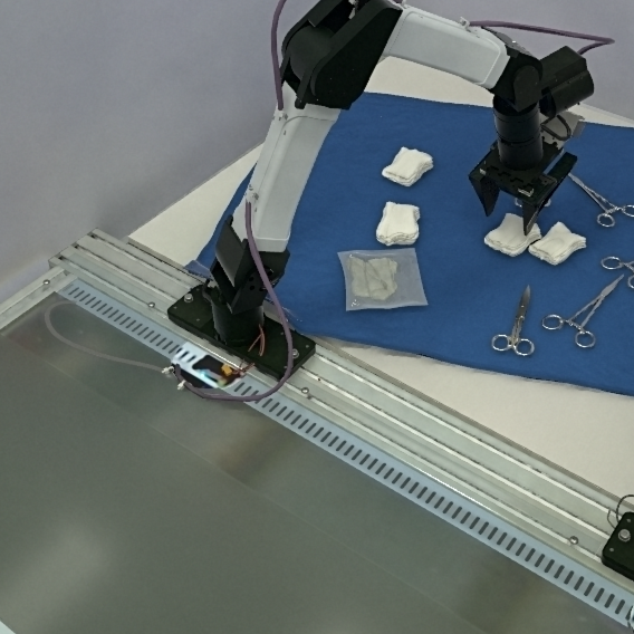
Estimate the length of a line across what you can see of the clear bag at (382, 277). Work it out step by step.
Actual size ≈ 10.4 cm
Edges: (345, 282), (419, 274)
Size in pixels = √((419 − 345)² + (282 − 274)²) = 74 px
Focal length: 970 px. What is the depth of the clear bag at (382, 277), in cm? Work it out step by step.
Depth = focal length × actual size / size in pixels = 970 × 10.4 / 74 = 136.3 cm
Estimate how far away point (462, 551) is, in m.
0.99
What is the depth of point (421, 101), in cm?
167.6
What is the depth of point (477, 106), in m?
1.66
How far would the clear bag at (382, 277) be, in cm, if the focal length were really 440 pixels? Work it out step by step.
Depth = focal length × actual size / size in pixels = 440 × 10.4 / 74 = 61.8 cm
